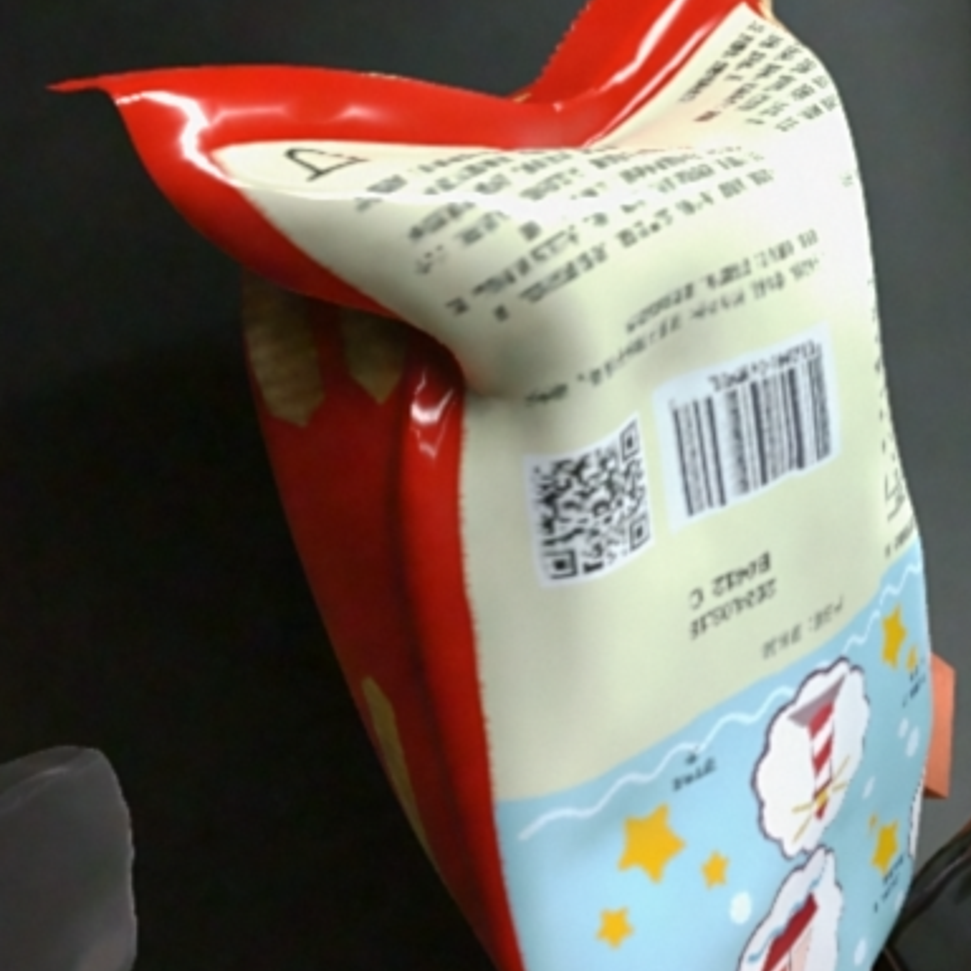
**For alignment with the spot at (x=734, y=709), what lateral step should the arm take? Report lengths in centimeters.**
Around 1.1cm to the right.

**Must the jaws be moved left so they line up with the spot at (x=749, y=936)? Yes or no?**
no

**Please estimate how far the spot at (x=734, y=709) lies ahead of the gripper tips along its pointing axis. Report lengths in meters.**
About 0.060m.

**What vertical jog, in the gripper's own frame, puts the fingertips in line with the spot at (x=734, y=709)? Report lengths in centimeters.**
Go 1.2cm down.

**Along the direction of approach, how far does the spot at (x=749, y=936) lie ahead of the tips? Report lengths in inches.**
2.1in forward.

